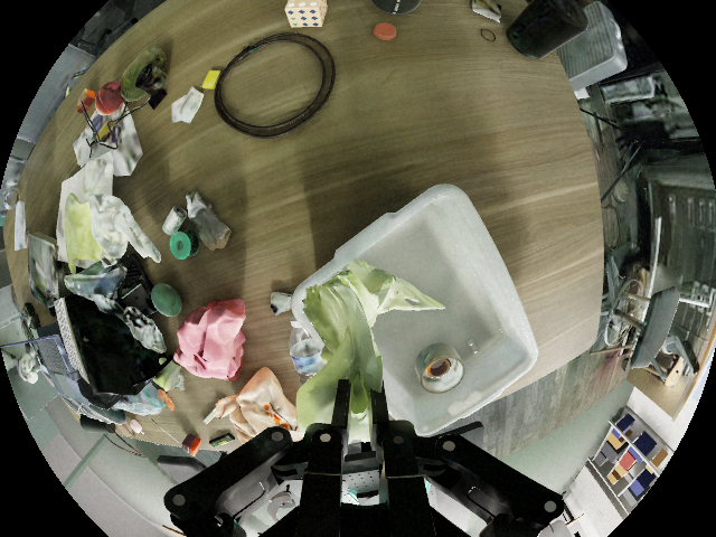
(1) Which direction and how far sideways to align the fingertips with the pink cloth at (200,347) in cm? Count right as positive.
Solution: -24.2
(2) Is the pink cloth at (200,347) still farther away than 30 cm along the line the tool tip is pointing?
Solution: No
